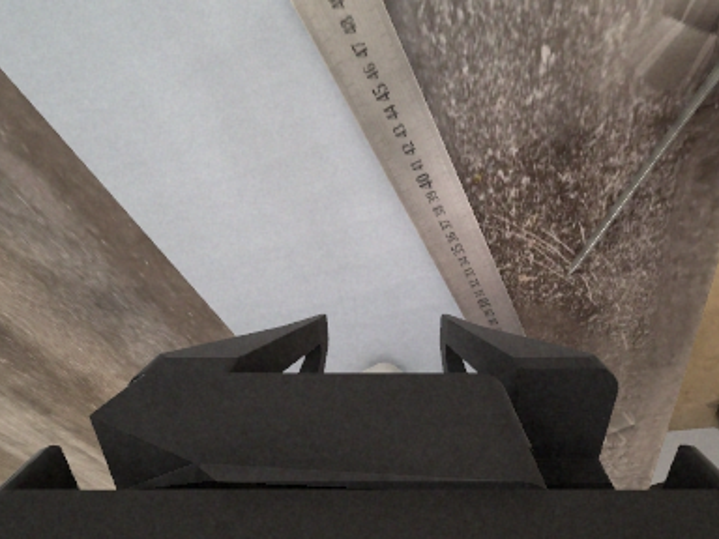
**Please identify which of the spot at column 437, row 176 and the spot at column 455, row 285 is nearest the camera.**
the spot at column 437, row 176

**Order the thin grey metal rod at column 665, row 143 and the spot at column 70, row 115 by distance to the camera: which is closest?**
the thin grey metal rod at column 665, row 143

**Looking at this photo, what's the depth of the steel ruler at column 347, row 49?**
around 15.9 cm

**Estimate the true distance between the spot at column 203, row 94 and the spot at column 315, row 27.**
around 6.7 cm

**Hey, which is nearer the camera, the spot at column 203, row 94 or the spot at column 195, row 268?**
the spot at column 203, row 94

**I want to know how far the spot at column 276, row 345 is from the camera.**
around 8.9 cm

